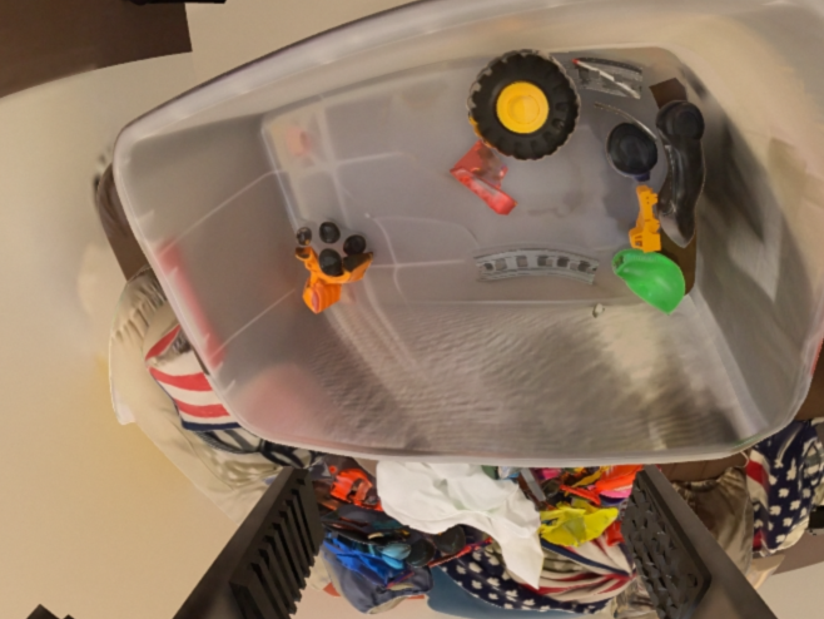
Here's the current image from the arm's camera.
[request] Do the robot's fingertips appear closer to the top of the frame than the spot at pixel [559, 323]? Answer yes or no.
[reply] No.
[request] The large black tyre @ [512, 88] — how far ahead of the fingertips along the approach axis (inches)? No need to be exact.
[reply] 8 in or so.
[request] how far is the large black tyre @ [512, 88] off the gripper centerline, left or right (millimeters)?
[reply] 35 mm right or so.
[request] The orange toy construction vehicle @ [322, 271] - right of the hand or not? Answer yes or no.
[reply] no
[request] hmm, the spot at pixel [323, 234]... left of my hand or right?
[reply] From what I can see, left.
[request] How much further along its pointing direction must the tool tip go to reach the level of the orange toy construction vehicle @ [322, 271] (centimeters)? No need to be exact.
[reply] Roughly 28 cm.
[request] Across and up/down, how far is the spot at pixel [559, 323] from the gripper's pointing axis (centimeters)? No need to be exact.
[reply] Go 9 cm right and 4 cm down.
